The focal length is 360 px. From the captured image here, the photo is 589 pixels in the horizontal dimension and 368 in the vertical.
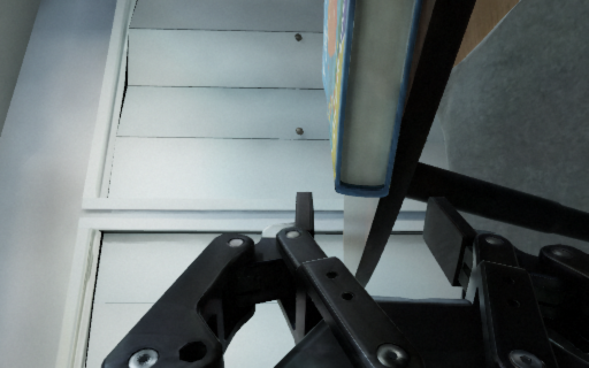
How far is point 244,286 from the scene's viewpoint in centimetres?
11.7

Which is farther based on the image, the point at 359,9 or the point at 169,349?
the point at 359,9

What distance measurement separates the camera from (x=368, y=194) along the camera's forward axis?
7.92 inches

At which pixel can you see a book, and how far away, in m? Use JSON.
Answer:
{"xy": [358, 112], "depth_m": 0.179}

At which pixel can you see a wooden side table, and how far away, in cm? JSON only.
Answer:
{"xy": [428, 85], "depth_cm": 16.4}

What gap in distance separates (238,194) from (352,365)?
209.1 centimetres

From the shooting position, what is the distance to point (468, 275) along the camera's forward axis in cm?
12.7

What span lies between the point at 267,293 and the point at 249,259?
0.015 meters

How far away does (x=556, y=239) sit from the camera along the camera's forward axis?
723 millimetres

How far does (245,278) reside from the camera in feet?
0.383

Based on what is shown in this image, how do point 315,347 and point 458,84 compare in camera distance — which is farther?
point 458,84

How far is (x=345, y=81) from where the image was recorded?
0.168 meters

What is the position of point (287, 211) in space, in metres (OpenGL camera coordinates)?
(-0.042, -0.152, -2.045)

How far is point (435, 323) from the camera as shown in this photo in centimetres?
8.6

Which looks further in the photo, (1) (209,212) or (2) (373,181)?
(1) (209,212)

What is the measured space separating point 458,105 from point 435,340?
1122 mm

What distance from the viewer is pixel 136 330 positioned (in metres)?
0.080

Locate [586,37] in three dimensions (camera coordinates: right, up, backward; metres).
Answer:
(0.519, 0.261, -0.649)

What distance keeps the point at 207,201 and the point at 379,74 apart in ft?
6.335
